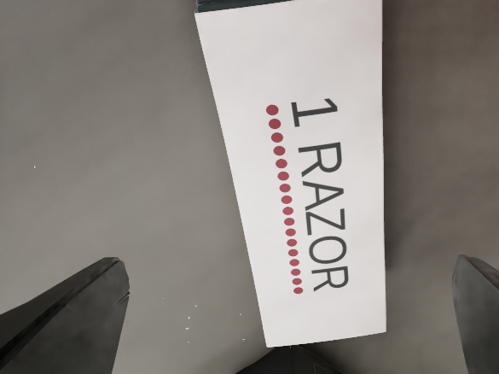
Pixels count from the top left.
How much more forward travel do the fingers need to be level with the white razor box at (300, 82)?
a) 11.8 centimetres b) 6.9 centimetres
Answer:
b) 6.9 centimetres
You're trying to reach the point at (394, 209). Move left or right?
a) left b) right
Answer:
b) right
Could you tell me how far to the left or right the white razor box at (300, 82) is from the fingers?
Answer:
right: 0.6 centimetres
